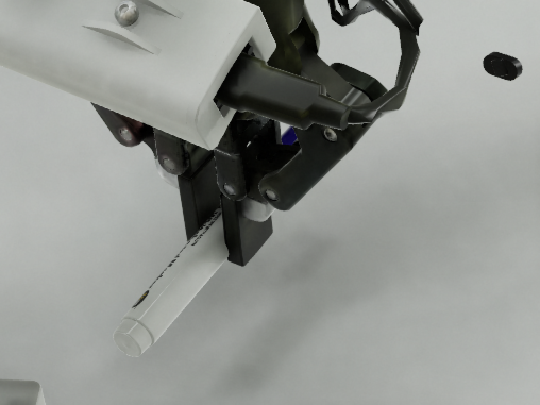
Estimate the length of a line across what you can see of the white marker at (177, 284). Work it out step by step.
Real span ≈ 1.5 cm
Opposite edges: (162, 271), (193, 297)
Span in pixels = sqrt((193 - 162)^2 + (297 - 271)^2) = 40 px
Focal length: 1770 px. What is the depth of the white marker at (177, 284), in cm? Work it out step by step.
Depth = focal length * real span / span in pixels = 1770 * 1.5 / 40 = 66.4 cm
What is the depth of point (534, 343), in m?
0.671
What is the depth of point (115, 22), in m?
0.481
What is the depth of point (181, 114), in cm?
46.4
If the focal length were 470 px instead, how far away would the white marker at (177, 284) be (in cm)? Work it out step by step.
Depth = focal length * real span / span in pixels = 470 * 1.5 / 40 = 17.6 cm
